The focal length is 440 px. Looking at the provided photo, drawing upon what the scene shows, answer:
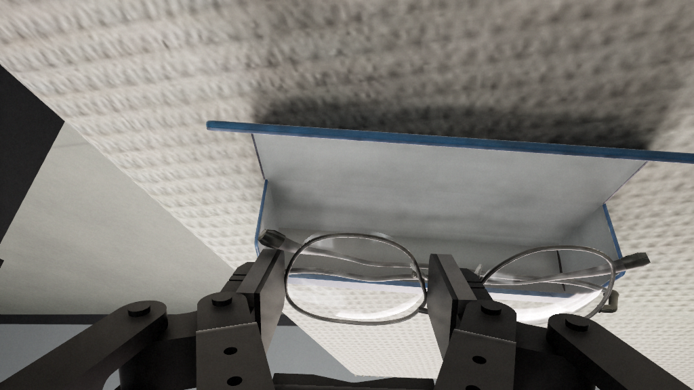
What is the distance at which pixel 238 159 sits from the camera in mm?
193

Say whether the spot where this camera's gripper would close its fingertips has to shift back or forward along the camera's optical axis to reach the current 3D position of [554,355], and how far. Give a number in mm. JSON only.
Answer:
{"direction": "back", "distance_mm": 52}

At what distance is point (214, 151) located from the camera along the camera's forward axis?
189 millimetres

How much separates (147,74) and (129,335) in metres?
0.096

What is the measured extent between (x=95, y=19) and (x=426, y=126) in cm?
11.5

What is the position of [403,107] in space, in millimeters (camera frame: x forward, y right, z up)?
(157, 20, 31)

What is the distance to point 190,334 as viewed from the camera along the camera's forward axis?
10.3 centimetres

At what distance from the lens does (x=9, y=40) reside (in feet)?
0.470

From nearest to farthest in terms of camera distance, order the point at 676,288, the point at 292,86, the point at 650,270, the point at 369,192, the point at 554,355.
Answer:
the point at 554,355 < the point at 292,86 < the point at 369,192 < the point at 650,270 < the point at 676,288

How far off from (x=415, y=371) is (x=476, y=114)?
533 millimetres

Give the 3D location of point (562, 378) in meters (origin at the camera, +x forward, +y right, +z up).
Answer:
(0.099, 0.049, -0.042)

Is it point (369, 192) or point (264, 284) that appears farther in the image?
point (369, 192)

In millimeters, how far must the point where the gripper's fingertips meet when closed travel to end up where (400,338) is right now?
328

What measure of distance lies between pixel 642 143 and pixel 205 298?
0.163m

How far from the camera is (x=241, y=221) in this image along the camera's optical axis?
246 millimetres

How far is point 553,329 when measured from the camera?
0.100 m

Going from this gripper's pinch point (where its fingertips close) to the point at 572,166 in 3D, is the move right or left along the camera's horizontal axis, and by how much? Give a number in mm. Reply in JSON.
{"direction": "right", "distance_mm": 87}

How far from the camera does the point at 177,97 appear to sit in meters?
0.161

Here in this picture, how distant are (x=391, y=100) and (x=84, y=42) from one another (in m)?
0.103

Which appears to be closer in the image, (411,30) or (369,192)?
(411,30)

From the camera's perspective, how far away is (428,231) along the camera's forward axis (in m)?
0.231

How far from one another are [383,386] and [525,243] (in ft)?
0.582

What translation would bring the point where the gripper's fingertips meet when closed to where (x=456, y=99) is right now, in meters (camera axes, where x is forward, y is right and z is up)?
(0.001, 0.035, 0.063)

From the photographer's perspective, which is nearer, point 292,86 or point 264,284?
point 264,284

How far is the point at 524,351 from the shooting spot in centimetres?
10.0

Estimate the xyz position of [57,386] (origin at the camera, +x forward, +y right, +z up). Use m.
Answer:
(0.077, -0.052, -0.034)

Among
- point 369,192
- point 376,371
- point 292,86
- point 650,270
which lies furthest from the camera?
point 376,371
